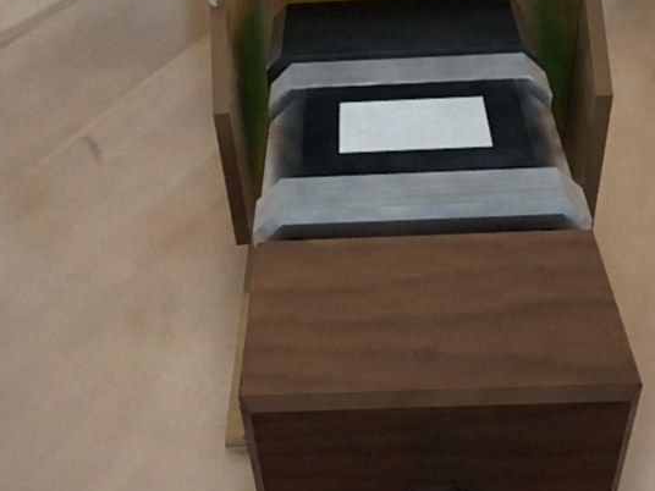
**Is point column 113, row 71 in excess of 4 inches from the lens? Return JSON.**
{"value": true}

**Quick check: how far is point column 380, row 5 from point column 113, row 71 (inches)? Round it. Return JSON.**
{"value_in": 4}

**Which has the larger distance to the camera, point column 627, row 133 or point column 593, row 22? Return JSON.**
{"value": "point column 627, row 133"}

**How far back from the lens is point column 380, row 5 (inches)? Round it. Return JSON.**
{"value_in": 6}

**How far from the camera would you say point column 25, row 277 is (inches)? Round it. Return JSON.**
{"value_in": 7}

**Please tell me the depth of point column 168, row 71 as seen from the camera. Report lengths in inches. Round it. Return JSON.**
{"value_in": 9}

